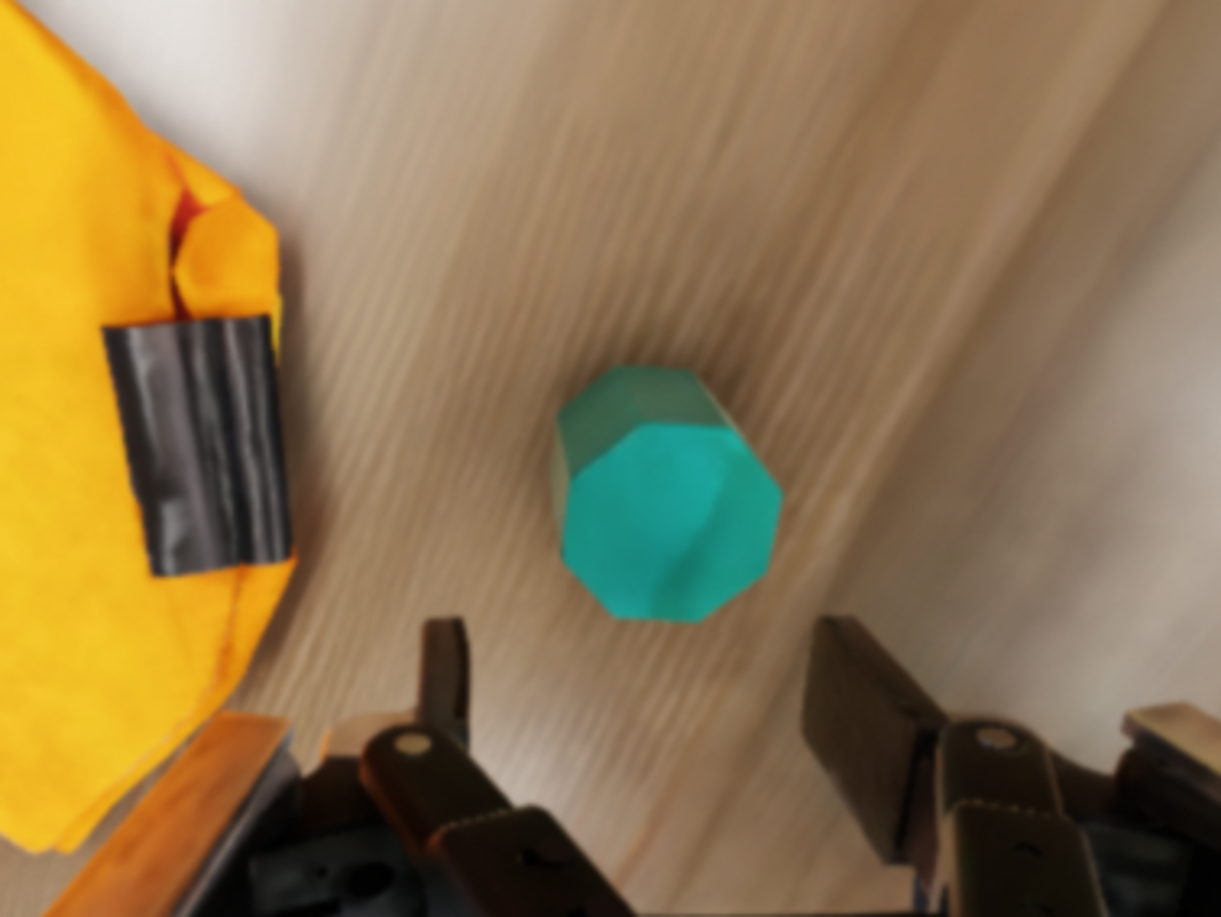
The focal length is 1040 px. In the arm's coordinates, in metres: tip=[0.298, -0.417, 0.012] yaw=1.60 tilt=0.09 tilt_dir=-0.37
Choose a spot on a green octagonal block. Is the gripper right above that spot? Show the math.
Green octagonal block: pixel (668, 510)
Where the gripper would land: (620, 602)
Error right in the picture ≈ 0.008 m
Error up in the picture ≈ 0.018 m
Picture right, in the arm's axes = (cos(yaw), sin(yaw)) = (cos(1.60), sin(1.60)) = (-0.029, 1.000)
Picture up, in the arm's axes = (-sin(yaw), cos(yaw)) = (-1.000, -0.029)
Move = error right × picture right + error up × picture up = 0.008 × (-0.029, 1.000) + 0.018 × (-1.000, -0.029) = (-0.018, 0.007) m
Goal = tip + move = (0.298, -0.417) + (-0.018, 0.007) = (0.280, -0.410) m
Distance to move = √((-0.018)² + 0.007²) = 0.019 m
Lined up (within 0.02 m)? 0.019 < 0.02, so yes
